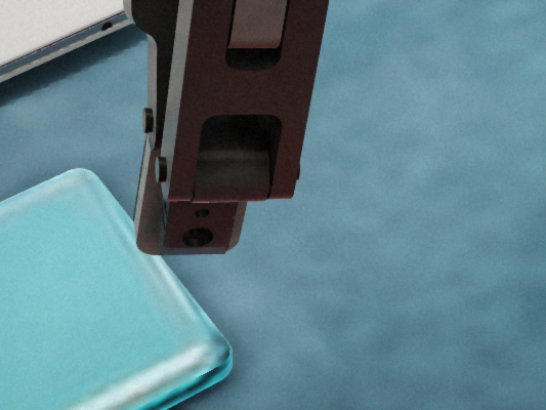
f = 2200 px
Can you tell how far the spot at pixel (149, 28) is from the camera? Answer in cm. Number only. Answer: 42.1
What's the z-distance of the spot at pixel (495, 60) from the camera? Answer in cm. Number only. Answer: 59.6
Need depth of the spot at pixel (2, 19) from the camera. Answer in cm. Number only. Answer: 58.4
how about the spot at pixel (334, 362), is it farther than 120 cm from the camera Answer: No
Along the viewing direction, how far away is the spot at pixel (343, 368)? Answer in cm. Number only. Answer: 53.3
